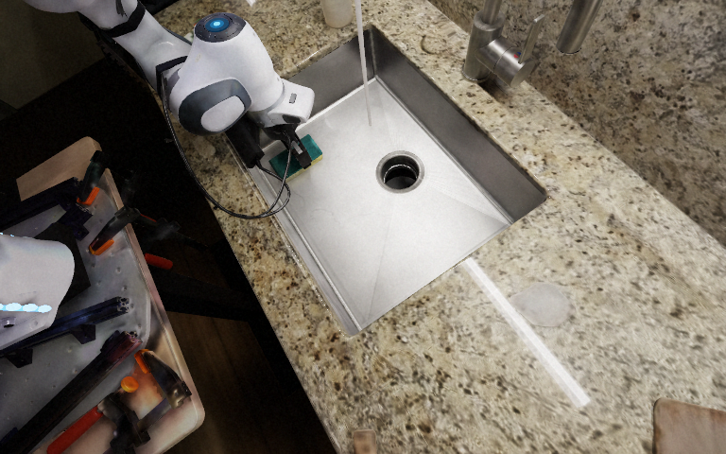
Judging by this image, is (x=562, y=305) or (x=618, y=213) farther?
(x=618, y=213)

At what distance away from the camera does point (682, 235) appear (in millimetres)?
459

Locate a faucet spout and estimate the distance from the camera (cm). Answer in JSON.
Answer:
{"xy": [582, 11], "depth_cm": 28.8}

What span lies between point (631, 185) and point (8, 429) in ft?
3.469

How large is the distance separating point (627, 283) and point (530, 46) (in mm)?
367

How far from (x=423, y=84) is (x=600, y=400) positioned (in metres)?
0.598

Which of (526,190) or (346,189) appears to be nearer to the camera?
(526,190)

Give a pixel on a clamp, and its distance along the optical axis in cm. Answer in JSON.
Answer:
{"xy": [127, 428], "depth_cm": 47.7}

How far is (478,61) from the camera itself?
555mm

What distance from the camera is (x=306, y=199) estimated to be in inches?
29.35

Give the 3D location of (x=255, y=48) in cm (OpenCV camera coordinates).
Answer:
(-15.8, -26.3, 47.1)

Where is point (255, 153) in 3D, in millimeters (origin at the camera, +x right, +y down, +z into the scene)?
(-194, -133, 578)

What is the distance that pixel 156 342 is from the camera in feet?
1.764

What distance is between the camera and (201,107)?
466mm

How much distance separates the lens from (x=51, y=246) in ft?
1.772

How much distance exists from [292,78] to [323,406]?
63.3 centimetres

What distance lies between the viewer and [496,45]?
0.513m

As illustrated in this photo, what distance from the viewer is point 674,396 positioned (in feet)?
1.310

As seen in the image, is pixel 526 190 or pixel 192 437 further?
pixel 192 437
